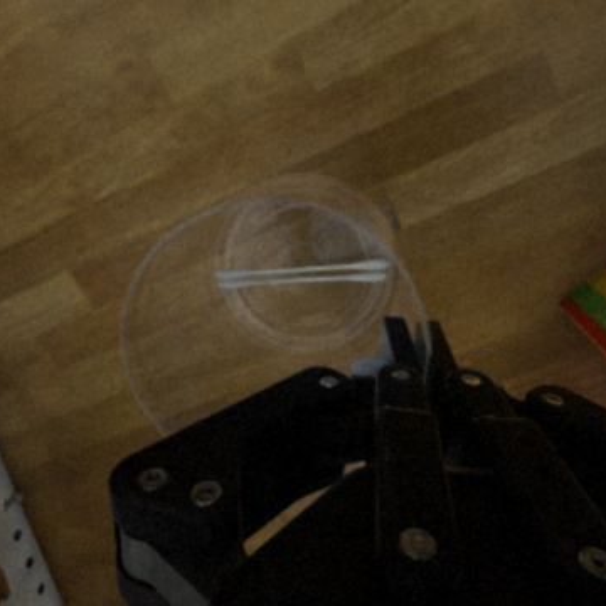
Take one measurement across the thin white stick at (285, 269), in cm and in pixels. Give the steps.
Actual span ~ 7.8 cm
Edges: (214, 274), (388, 264)
Span in pixels = sqrt((388 - 214)**2 + (274 - 264)**2) = 174 px
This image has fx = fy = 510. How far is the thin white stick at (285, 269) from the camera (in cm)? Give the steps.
Distance from the camera = focal length * actual span / span in pixels = 510 * 7.8 / 174 = 22.9 cm
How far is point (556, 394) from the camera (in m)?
0.12
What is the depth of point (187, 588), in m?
0.08
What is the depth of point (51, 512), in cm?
36.5
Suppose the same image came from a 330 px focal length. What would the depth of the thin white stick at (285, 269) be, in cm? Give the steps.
Distance from the camera = focal length * actual span / span in pixels = 330 * 7.8 / 174 = 14.8 cm
